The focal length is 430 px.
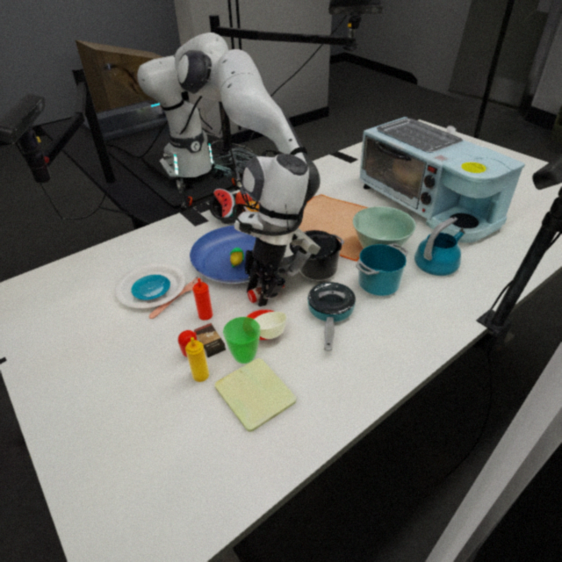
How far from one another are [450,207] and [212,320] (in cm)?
79.2

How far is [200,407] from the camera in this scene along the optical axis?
2.773 ft

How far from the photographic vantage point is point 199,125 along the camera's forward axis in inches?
59.80

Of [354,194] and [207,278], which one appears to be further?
[354,194]

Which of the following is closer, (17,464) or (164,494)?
(164,494)

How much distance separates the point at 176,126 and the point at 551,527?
70.36 inches

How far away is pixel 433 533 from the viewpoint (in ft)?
4.49

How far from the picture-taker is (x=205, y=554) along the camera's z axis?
2.136 feet

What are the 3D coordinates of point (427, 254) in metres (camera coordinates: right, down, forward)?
(0.370, -0.068, 1.100)

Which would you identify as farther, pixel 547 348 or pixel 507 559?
pixel 547 348

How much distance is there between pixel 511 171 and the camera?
3.707 ft

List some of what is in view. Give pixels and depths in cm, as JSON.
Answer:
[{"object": "light blue toaster oven", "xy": [437, 179], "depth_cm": 120.2}, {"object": "light yellow cutting board", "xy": [249, 400], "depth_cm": 84.5}, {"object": "teal kettle", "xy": [439, 262], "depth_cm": 110.7}, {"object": "teal pot", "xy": [385, 279], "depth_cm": 103.4}, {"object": "cream bowl", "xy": [270, 322], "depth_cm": 99.5}, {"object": "toy watermelon slice", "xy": [227, 198], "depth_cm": 135.3}]

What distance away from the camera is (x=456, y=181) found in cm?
115.6

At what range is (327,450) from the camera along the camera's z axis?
2.537 ft

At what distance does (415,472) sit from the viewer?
151.6 cm

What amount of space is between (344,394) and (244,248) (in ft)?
1.78

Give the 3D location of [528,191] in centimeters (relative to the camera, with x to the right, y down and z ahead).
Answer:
(83.0, -29.9, 145.8)

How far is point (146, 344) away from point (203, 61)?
709 mm
